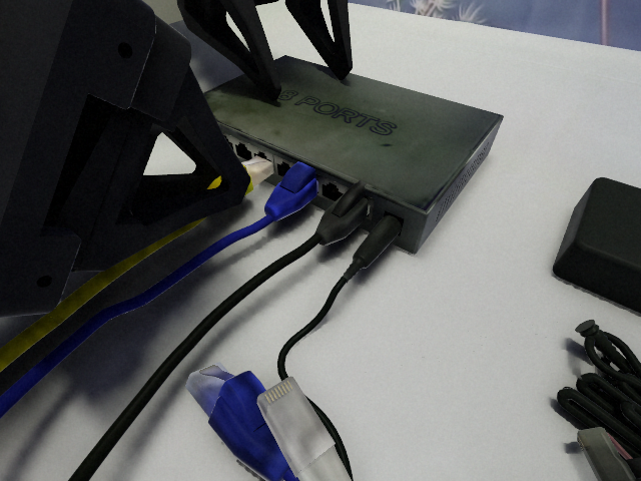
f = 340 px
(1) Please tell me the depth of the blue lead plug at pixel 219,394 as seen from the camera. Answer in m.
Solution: Estimated at 0.097 meters.
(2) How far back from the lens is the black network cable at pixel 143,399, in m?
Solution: Depth: 0.094 meters.
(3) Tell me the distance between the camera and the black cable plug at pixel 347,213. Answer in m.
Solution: Estimated at 0.142 meters.
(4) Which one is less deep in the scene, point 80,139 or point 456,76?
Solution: Point 80,139 sits closer.
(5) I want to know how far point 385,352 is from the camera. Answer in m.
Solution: I'd estimate 0.123 meters.
